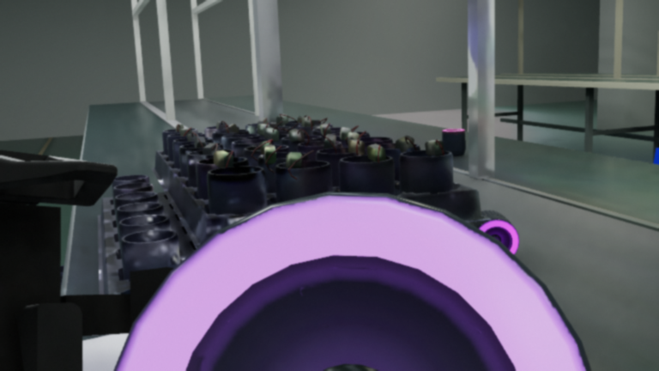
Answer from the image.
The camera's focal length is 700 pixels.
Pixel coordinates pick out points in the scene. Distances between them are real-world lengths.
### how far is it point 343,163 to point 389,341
68.2 cm

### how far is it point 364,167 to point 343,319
66.8 cm

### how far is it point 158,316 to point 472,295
3.7 cm

